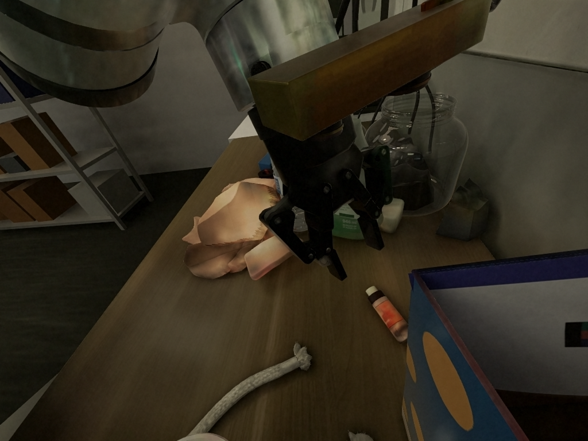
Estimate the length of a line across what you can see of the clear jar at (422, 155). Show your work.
Physical span ~ 22.5 cm
Edges: (403, 95), (440, 209)
Span in the image = sqrt((440 - 403)**2 + (209 - 95)**2) = 120 px
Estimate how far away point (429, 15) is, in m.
0.10
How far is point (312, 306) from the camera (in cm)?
33.5
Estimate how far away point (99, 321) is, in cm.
37.1
